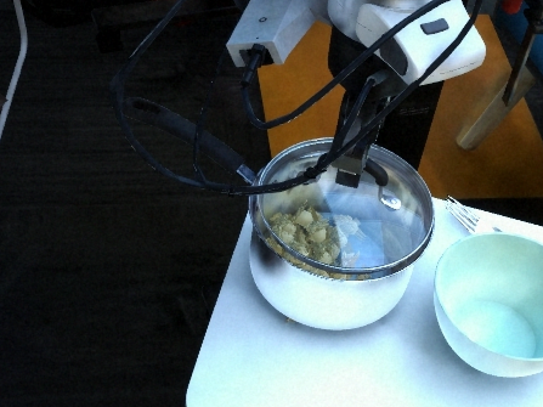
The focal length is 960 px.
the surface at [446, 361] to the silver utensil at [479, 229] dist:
0.2 metres
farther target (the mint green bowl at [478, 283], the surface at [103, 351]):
The surface at [103, 351]
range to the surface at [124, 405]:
1.5 metres
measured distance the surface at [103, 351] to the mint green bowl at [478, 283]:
0.8 metres
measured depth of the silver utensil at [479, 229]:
1.0 metres
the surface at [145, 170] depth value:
1.9 metres
